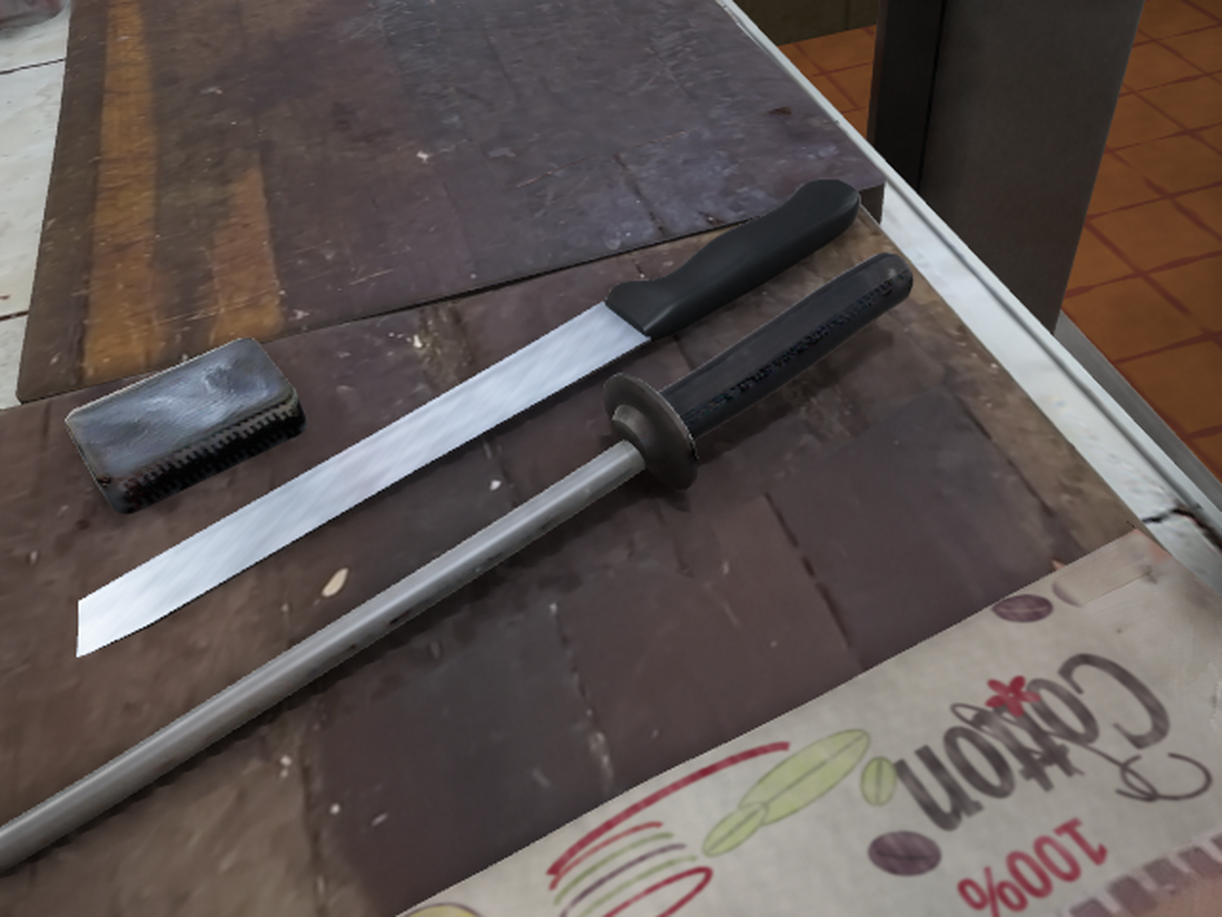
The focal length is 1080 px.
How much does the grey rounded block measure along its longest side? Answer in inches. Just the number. 3.1
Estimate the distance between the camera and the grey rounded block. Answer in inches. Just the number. 16.0
